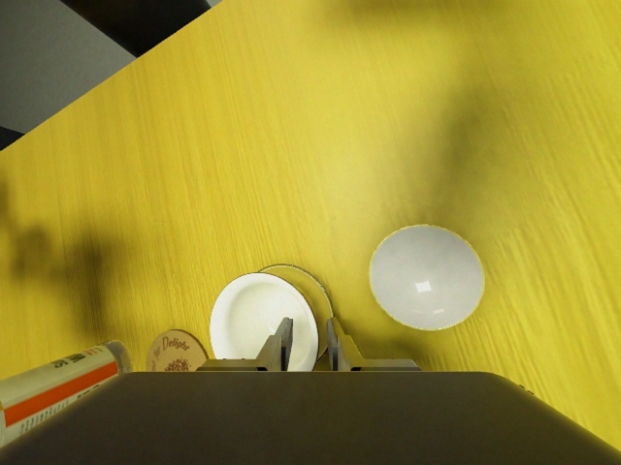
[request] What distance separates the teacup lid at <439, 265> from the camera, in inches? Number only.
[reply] 6.7
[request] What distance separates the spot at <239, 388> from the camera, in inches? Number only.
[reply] 2.7
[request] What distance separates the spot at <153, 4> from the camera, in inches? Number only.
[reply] 12.5
